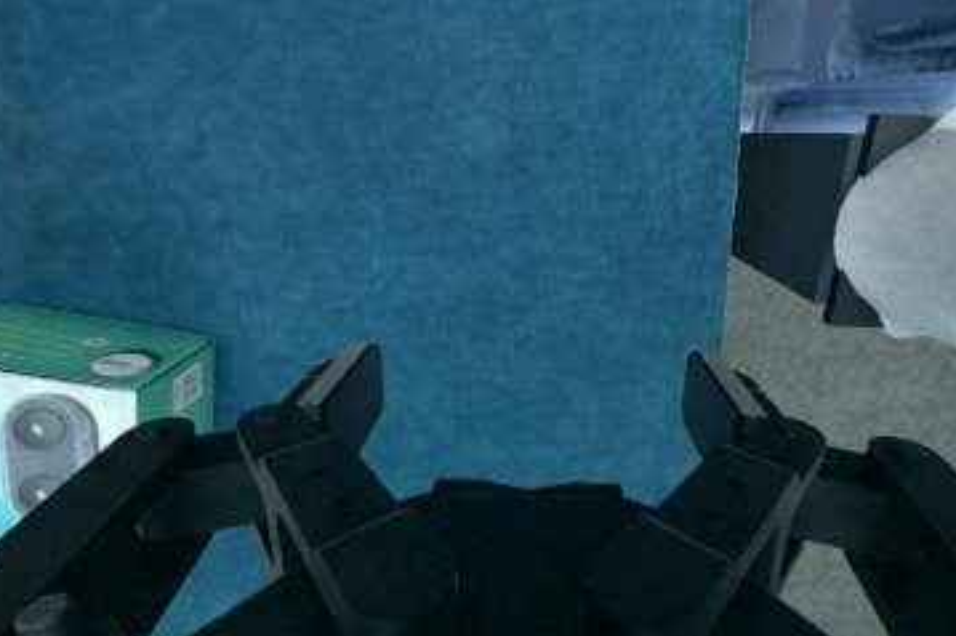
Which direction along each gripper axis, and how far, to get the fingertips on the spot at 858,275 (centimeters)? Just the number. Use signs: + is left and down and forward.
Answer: [-25.4, 4.1, 26.4]
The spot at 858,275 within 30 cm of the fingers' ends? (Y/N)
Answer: N.
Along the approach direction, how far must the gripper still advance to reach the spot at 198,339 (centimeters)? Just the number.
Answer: 25.8
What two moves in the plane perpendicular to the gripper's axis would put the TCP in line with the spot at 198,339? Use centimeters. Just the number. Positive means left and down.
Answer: [28.2, 9.6]
